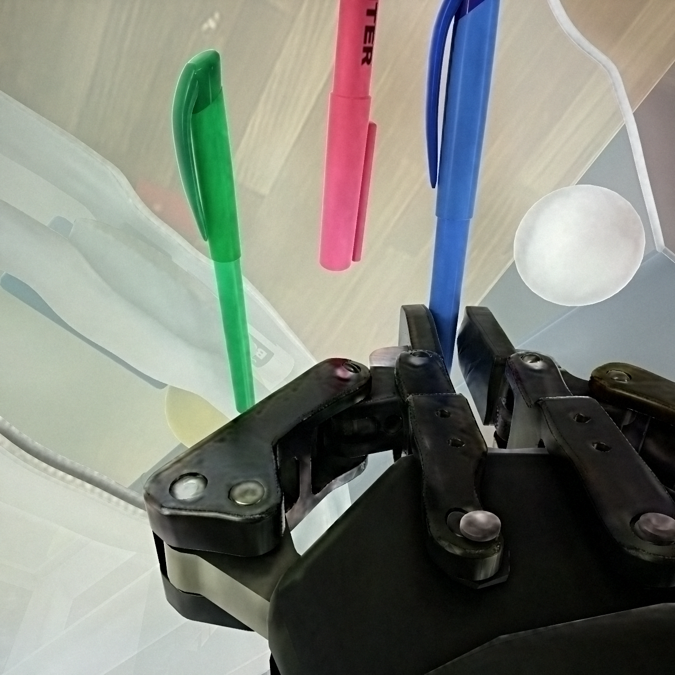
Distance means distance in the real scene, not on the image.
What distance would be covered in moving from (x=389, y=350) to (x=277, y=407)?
0.153 feet

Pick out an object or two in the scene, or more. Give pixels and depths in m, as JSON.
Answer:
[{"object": "white disc", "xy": [561, 229], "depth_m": 0.166}, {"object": "green marker", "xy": [241, 374], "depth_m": 0.211}, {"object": "pink highlighter", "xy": [343, 189], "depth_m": 0.168}]

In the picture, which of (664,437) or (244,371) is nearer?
(664,437)

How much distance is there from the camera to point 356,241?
0.603 ft

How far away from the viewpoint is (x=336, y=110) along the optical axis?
15.5 cm

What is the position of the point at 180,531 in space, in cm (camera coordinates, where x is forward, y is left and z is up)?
(8.3, 2.5, -3.1)

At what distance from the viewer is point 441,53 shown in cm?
12.9

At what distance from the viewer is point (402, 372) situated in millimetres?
120

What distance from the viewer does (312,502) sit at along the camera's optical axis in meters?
0.12

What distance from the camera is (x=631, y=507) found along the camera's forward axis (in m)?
0.08

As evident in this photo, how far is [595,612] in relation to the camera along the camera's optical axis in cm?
6.9

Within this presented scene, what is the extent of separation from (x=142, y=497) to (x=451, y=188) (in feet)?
0.40

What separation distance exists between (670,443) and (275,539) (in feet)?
0.30

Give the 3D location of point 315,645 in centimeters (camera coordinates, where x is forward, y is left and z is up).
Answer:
(6.5, 0.3, -3.8)

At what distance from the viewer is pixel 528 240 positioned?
6.88 inches

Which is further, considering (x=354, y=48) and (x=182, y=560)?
(x=354, y=48)

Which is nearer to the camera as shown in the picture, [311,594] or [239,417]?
[311,594]

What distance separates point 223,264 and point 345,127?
6.1cm
